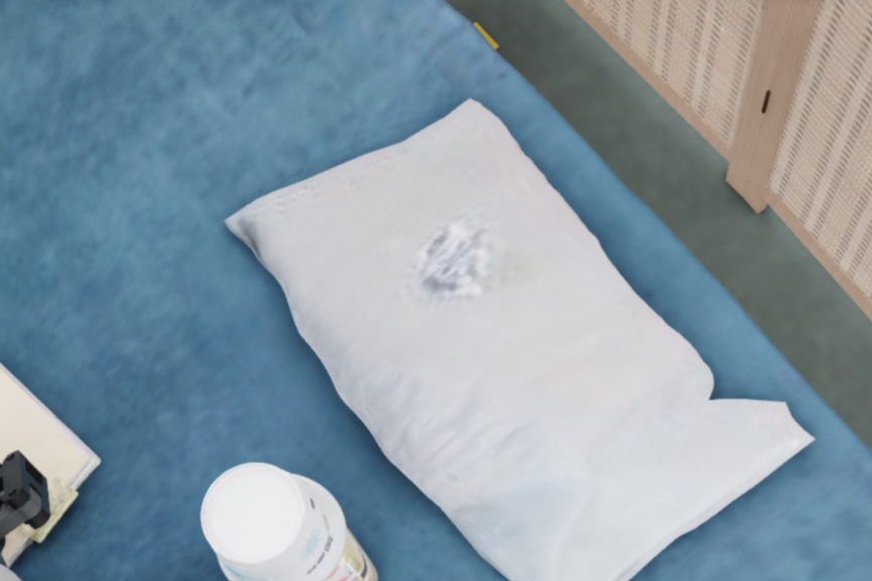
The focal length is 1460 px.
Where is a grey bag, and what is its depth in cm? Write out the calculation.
Pixel: (414, 255)
Edges: (335, 167), (685, 533)
Size in the image = √((685 - 335)² + (533 - 167)²) = 506 px
Actual size ≈ 35.2 cm
Depth = focal length · actual size / size in the image = 1460 · 35.2 / 506 = 101.6 cm
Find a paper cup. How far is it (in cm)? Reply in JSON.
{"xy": [261, 513], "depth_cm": 75.3}
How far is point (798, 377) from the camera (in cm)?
101.3
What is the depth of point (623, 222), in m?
1.043
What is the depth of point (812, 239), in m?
1.777
